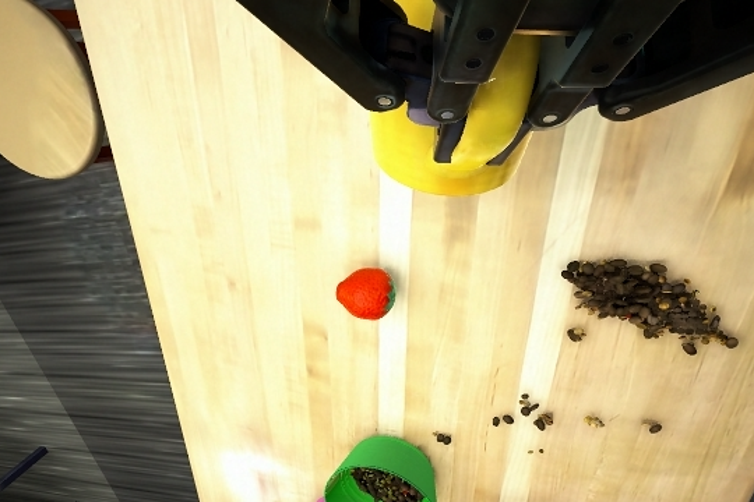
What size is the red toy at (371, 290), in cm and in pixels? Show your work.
Real size ≈ 4.5 cm
Opposite edges: (347, 311), (389, 275)
Apparent size = √((389 - 347)² + (311 - 275)²) = 55 px
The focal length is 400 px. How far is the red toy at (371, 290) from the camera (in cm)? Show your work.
Depth = focal length · real size / apparent size = 400 · 4.5 / 55 = 32.7 cm
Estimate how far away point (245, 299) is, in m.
0.404
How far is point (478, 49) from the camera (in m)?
0.084
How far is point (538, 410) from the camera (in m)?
0.371
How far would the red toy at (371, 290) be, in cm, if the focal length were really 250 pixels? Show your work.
Depth = focal length · real size / apparent size = 250 · 4.5 / 55 = 20.5 cm
